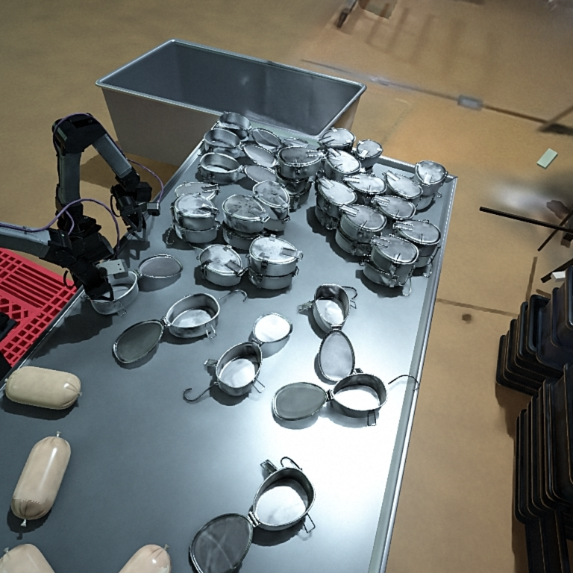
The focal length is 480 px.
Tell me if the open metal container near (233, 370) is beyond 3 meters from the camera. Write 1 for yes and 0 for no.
0
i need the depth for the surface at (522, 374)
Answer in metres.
2.27
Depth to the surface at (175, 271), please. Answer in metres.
1.62
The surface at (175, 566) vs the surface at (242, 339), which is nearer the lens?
surface at (175, 566)
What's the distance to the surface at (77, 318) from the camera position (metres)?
1.50
